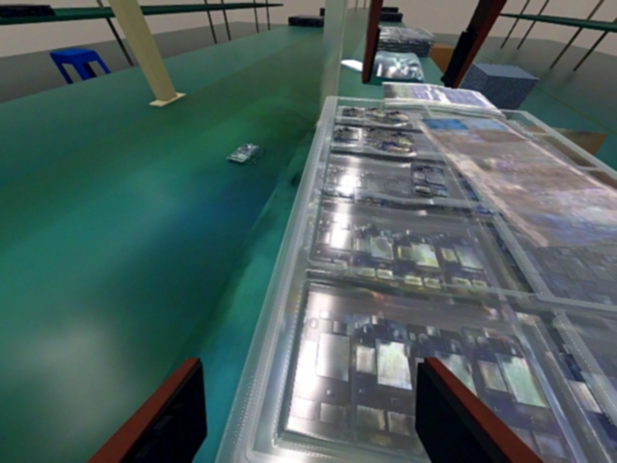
Of the two, the circuit board located at (432,180) and the surface at (423,409), the one nearest the camera is the surface at (423,409).
Between the surface at (52,331) and the surface at (302,135), the one closer to the camera is the surface at (52,331).
Seen from the camera, the surface at (47,433) lies at a depth of 0.133 meters.
Comparing the surface at (165,291) and the surface at (51,141), the more distant object is the surface at (51,141).
As far as I can tell, the surface at (137,163) is 0.343 meters from the camera.
